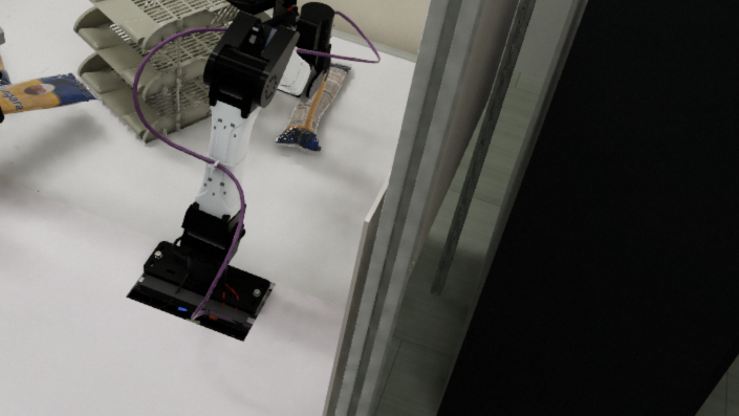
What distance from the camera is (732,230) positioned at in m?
1.680

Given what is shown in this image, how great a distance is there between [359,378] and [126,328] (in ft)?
1.564

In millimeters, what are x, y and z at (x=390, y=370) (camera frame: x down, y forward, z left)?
(408, 2415, -52)

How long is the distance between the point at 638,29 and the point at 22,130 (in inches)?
43.16

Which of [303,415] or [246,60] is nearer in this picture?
[246,60]

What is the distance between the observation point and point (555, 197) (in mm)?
1752

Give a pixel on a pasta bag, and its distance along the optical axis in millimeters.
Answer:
(47, 94), 1648 millimeters

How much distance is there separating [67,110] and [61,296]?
45.3 centimetres

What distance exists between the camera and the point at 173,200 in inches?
65.69

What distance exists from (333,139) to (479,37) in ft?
1.716

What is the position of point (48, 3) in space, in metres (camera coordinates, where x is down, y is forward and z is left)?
(-0.440, 2.011, 0.691)

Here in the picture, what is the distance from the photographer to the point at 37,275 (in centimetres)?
150.5

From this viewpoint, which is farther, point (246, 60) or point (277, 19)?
point (277, 19)

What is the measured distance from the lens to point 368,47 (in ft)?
6.859

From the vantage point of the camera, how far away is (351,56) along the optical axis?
6.692 feet

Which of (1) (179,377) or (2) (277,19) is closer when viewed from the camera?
(1) (179,377)

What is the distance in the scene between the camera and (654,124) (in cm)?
158.4

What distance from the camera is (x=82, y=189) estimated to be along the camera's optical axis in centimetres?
165.4
